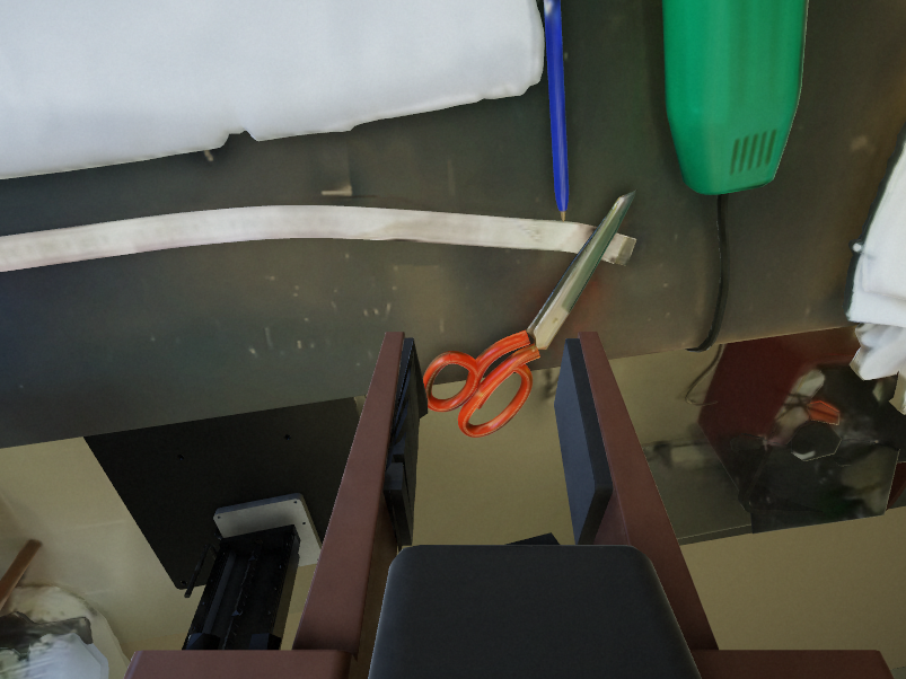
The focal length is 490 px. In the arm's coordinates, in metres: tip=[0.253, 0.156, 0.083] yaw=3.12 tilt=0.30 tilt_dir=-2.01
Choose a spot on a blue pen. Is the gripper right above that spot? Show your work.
Blue pen: pixel (551, 7)
Going straight down, the gripper lands at: (440, 192)
Gap right in the image ≈ 0.056 m
Gap up in the image ≈ 0.092 m
Image right, in the arm's axes = (cos(yaw), sin(yaw)) = (cos(3.12), sin(3.12)) = (-1.000, 0.022)
Image up, in the arm's axes = (-sin(yaw), cos(yaw)) = (-0.022, -1.000)
Move = gap right × image right + gap up × image up = 0.056 × (-1.000, 0.022) + 0.092 × (-0.022, -1.000) = (-0.058, -0.091) m
Goal = tip + move = (0.253, 0.156) + (-0.058, -0.091) = (0.195, 0.065) m
Length of the move = √((-0.058)² + (-0.091)²) = 0.108 m
Lined up (within 0.02 m)? 0.108 ≥ 0.02, so no
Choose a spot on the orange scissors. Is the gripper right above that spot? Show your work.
Orange scissors: pixel (553, 315)
Going straight down, the gripper lands at: (440, 192)
Gap right in the image ≈ 0.069 m
Gap up in the image ≈ -0.079 m
Image right, in the arm's axes = (cos(yaw), sin(yaw)) = (cos(3.12), sin(3.12)) = (-1.000, 0.022)
Image up, in the arm's axes = (-sin(yaw), cos(yaw)) = (-0.022, -1.000)
Move = gap right × image right + gap up × image up = 0.069 × (-1.000, 0.022) + (-0.079) × (-0.022, -1.000) = (-0.067, 0.081) m
Goal = tip + move = (0.253, 0.156) + (-0.067, 0.081) = (0.186, 0.237) m
Length of the move = √((-0.067)² + 0.081²) = 0.105 m
Lined up (within 0.02 m)? 0.105 ≥ 0.02, so no
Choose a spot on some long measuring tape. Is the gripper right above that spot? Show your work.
Long measuring tape: pixel (167, 234)
Going straight down, the gripper lands at: (440, 192)
Gap right in the image ≈ -0.150 m
Gap up in the image ≈ -0.017 m
Image right, in the arm's axes = (cos(yaw), sin(yaw)) = (cos(3.12), sin(3.12)) = (-1.000, 0.022)
Image up, in the arm's axes = (-sin(yaw), cos(yaw)) = (-0.022, -1.000)
Move = gap right × image right + gap up × image up = -0.150 × (-1.000, 0.022) + (-0.017) × (-0.022, -1.000) = (0.150, 0.014) m
Goal = tip + move = (0.253, 0.156) + (0.150, 0.014) = (0.403, 0.170) m
Length of the move = √(0.150² + 0.014²) = 0.151 m
Lined up (within 0.02 m)? 0.151 ≥ 0.02, so no
